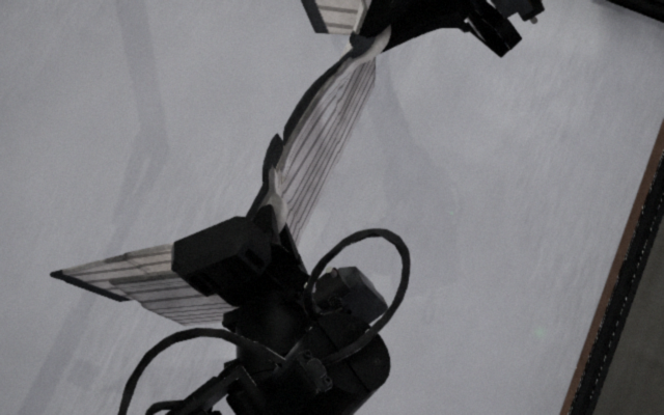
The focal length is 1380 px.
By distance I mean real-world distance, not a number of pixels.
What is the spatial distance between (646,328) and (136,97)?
1056mm

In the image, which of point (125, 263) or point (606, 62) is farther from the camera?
point (606, 62)

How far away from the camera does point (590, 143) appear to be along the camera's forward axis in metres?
1.417

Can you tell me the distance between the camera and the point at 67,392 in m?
1.302

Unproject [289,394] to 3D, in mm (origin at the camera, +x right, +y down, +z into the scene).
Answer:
(-26, 115, 848)

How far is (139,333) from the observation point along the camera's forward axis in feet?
4.348

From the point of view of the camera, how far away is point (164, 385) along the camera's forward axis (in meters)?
1.309

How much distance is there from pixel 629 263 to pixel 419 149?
0.238 m

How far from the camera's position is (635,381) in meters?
2.121

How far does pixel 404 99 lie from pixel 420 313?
23.0cm

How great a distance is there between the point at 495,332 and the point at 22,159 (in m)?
0.501

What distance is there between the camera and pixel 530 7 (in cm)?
104.2

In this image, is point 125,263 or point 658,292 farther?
point 658,292

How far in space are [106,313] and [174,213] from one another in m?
0.121

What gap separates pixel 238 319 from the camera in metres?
0.963

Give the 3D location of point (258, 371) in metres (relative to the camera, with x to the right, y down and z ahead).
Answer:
(-0.049, 0.110, 0.921)

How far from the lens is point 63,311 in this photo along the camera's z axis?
132.9 cm

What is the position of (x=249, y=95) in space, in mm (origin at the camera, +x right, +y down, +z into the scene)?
(-85, -115, 1418)

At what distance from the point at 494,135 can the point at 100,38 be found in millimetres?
420

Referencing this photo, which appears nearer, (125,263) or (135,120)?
(125,263)

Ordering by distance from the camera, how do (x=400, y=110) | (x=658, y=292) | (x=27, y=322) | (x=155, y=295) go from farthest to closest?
(x=658, y=292) > (x=400, y=110) > (x=27, y=322) > (x=155, y=295)

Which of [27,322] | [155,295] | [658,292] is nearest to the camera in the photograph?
[155,295]

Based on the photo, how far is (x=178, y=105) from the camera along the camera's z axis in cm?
141.1
